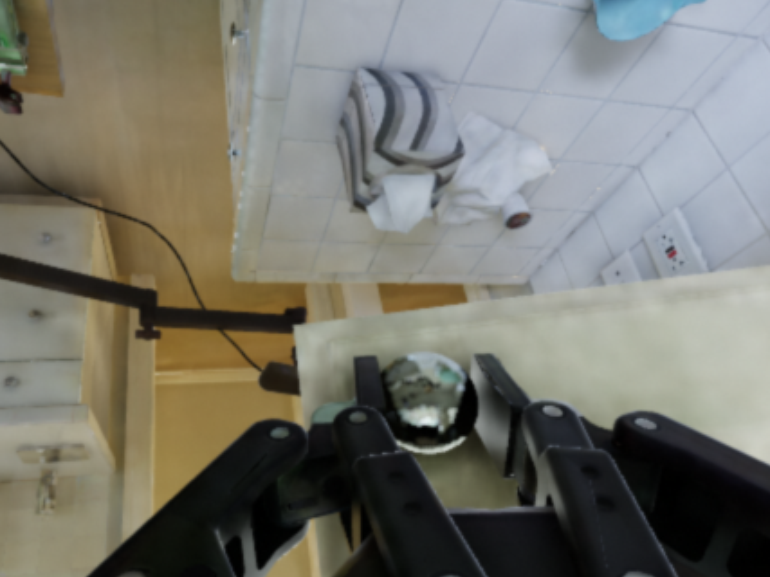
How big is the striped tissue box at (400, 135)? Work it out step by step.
Actual size ≈ 19.8 cm
Endpoints: (392, 230), (407, 72)
Size in pixels = sqrt((407 - 392)^2 + (230 - 72)^2) = 159 px
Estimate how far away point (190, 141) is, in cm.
188.7
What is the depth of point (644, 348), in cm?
18.2
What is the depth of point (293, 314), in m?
0.856
